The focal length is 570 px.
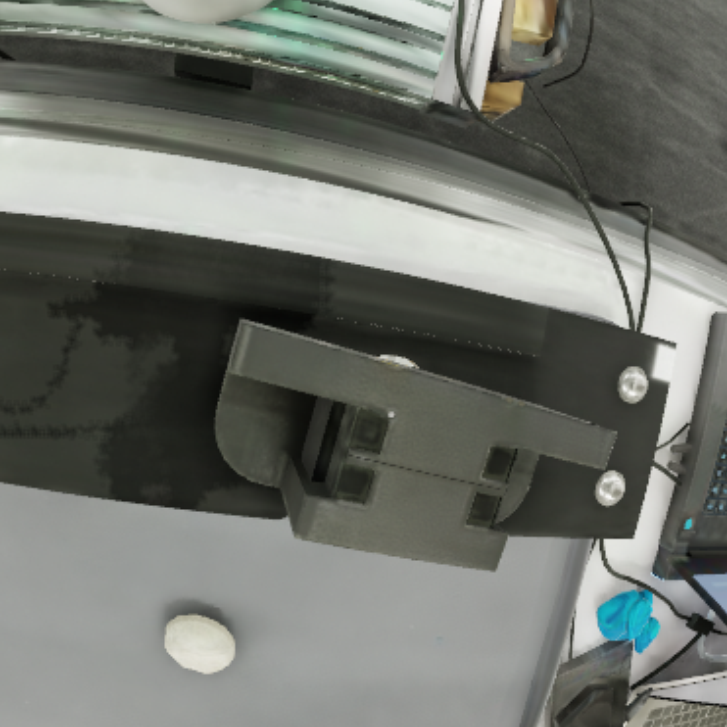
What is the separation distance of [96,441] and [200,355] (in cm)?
4.0

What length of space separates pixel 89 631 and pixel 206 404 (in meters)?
0.380

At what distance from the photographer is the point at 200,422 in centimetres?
16.0

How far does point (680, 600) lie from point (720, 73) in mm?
1657

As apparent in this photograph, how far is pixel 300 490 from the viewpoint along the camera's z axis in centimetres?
13.0

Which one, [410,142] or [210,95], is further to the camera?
[410,142]

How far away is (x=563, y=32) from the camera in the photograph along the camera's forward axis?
46.0cm

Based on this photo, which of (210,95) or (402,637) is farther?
(402,637)

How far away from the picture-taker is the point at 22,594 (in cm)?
39.4

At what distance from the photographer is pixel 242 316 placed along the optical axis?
0.160 metres

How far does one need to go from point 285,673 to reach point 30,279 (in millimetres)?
428

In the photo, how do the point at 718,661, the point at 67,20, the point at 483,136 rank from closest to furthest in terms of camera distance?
the point at 67,20
the point at 718,661
the point at 483,136

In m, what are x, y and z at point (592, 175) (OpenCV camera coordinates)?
(0.578, -0.491, 1.328)

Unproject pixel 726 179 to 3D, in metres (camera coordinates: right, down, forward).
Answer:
(1.087, -0.584, 1.432)

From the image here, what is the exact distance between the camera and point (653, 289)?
1.635 feet

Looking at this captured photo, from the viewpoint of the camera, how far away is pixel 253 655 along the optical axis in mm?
443

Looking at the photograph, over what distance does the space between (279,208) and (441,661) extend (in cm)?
42.6

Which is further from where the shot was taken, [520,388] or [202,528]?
[202,528]

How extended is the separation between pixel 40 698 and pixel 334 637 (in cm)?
28.8

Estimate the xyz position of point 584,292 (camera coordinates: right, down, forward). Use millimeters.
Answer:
(197, -65, 481)

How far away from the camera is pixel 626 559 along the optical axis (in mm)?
524

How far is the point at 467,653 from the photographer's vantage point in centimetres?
48.9

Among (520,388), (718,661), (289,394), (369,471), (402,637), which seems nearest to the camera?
(369,471)
